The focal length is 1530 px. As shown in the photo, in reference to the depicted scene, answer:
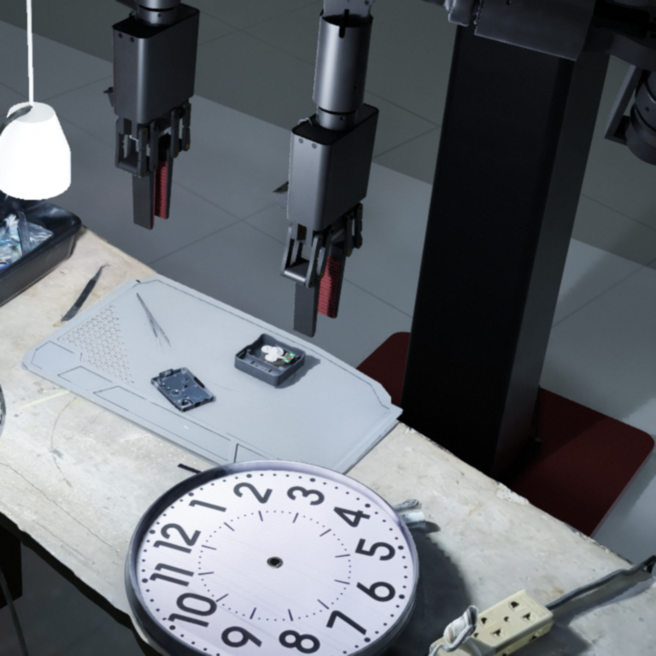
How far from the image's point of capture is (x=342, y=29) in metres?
1.386

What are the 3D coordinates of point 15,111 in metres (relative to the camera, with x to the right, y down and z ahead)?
(-0.246, -0.170, 1.200)

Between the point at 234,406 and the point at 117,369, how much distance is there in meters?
0.131

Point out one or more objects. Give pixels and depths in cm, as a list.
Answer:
- black tweezers (92,286): 167.4 cm
- power cord (600,582): 136.0 cm
- round clock (274,573): 131.4 cm
- black plastic back cover (181,397): 153.0 cm
- dark grey plastic housing (253,355): 158.4 cm

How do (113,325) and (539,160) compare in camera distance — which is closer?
(113,325)

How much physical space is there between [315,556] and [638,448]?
1.129m

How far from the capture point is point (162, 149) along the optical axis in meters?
1.601

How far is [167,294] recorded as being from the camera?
1681 mm

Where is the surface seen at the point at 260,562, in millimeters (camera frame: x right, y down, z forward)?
(-58, 203, 1323)

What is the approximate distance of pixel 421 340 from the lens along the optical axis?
212.4 cm

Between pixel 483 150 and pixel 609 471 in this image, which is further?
pixel 609 471

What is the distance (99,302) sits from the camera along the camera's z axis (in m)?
1.653

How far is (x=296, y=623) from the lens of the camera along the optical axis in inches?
50.02

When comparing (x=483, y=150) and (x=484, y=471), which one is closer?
(x=483, y=150)

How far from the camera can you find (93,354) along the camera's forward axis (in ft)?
5.183

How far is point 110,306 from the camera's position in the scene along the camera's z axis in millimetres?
1652

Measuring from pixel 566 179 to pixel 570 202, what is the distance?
60mm

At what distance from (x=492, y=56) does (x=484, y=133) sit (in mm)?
103
